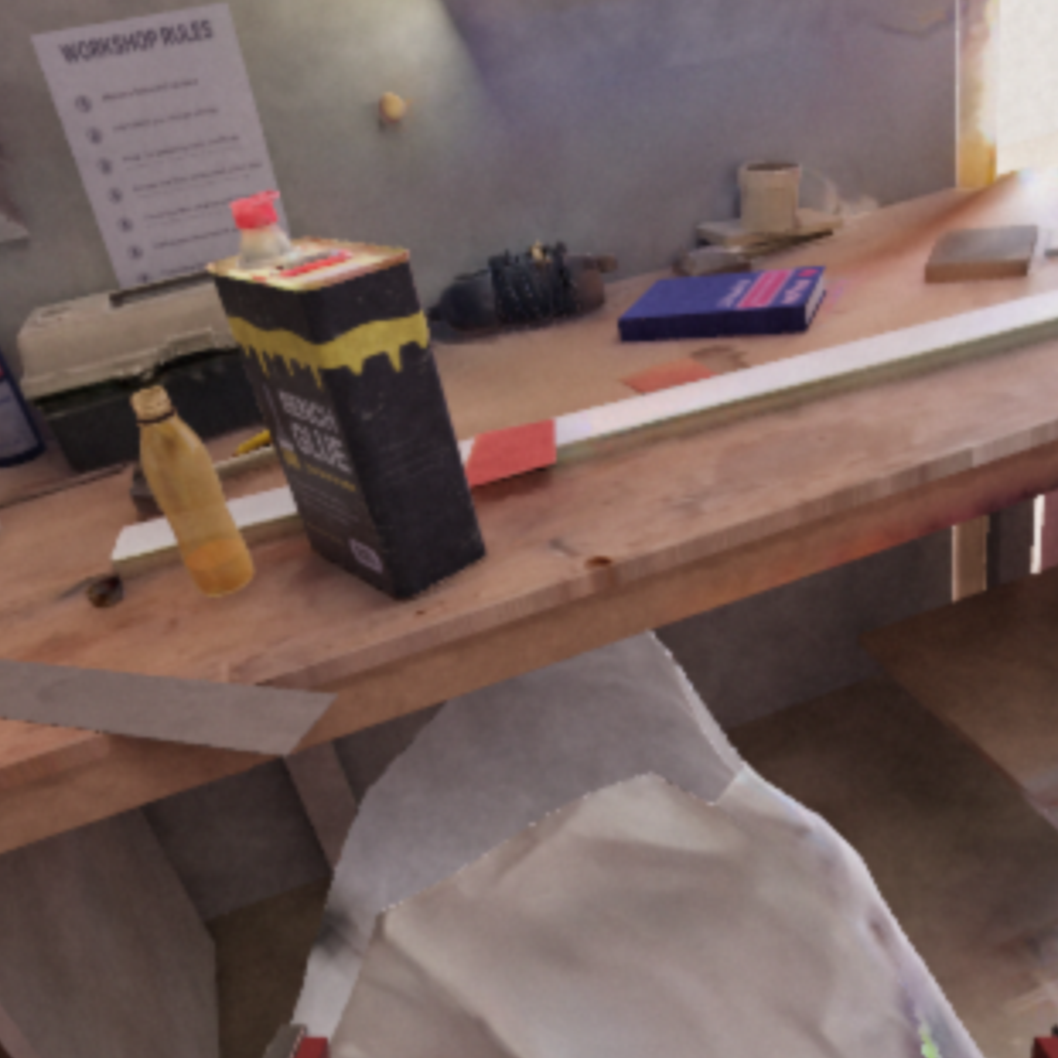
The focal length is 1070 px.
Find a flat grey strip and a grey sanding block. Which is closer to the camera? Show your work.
Flat grey strip: at (189, 718), depth ≈ 75.0 cm
Grey sanding block: at (994, 257), depth ≈ 119.9 cm
Depths: 75.0 < 119.9
Closer: flat grey strip
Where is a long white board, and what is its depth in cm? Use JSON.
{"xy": [953, 342], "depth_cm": 101.1}
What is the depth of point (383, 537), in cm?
80.4
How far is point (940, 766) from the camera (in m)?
1.749
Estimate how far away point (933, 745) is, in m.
1.791
